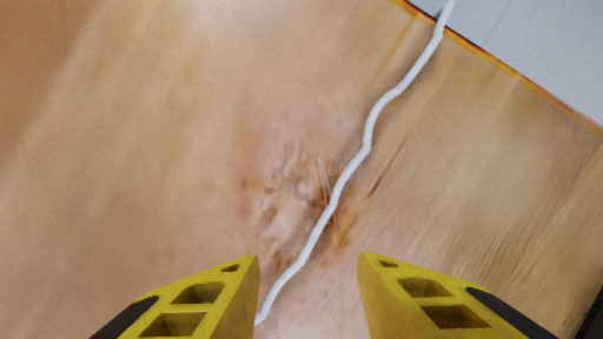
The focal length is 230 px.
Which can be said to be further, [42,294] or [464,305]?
[42,294]

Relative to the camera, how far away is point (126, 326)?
5.0 cm

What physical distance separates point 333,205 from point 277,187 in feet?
0.165

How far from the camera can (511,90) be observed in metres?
0.190

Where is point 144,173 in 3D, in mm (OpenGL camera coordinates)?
(-134, -4, -195)

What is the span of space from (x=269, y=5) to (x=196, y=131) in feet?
0.392

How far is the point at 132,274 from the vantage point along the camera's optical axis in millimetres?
200

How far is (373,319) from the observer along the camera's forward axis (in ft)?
0.245

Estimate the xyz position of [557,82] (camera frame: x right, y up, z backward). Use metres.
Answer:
(1.023, 0.346, -0.916)

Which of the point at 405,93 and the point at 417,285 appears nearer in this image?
the point at 417,285

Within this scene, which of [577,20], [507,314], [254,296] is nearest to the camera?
[507,314]

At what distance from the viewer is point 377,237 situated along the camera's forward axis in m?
0.197

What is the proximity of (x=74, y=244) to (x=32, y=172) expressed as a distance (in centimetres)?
7.1

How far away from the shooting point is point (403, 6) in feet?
0.612

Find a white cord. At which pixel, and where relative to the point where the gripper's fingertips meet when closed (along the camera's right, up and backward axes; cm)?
(445, 13), offset (11.3, 16.3, -9.3)

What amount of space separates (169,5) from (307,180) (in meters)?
0.184

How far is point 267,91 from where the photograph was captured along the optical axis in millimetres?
191

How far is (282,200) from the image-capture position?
196 millimetres
